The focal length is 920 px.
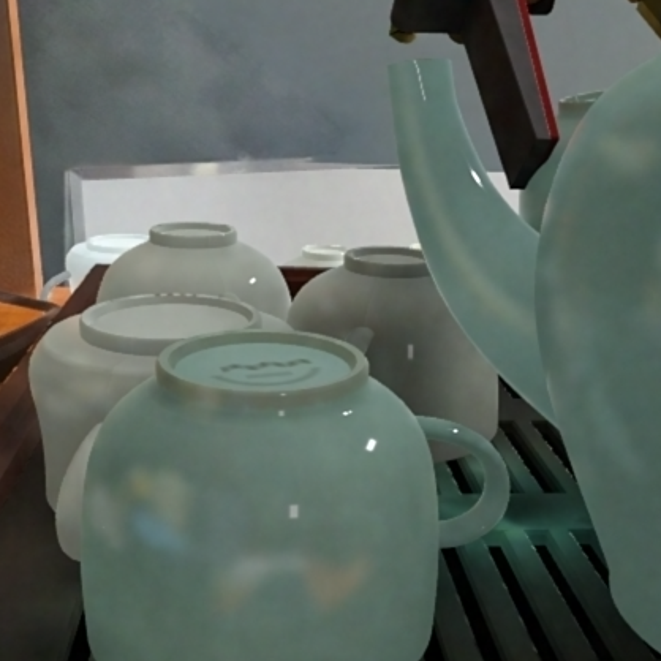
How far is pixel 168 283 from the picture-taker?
0.257 meters

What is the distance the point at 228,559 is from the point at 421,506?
3.3 cm

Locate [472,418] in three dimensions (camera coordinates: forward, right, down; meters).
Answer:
(0.237, 0.037, 0.023)

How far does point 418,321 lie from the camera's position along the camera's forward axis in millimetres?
229

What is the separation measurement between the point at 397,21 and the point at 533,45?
0.047m

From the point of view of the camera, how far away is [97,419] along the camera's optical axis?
18.2cm

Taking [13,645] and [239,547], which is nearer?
[239,547]

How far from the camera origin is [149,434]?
0.454 feet

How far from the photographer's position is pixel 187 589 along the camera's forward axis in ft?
0.429

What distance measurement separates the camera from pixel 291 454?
0.435ft

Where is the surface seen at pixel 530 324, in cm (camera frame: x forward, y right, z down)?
(17.5, 3.8, -0.1)

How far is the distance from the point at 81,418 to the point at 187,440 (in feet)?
0.186

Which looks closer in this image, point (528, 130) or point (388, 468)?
point (388, 468)

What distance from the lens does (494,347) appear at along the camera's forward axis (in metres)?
0.183

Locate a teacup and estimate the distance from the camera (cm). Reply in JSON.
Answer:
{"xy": [220, 472], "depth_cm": 13.1}

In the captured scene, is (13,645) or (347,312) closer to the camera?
(13,645)

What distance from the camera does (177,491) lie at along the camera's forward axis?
131mm

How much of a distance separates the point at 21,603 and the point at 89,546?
0.034m
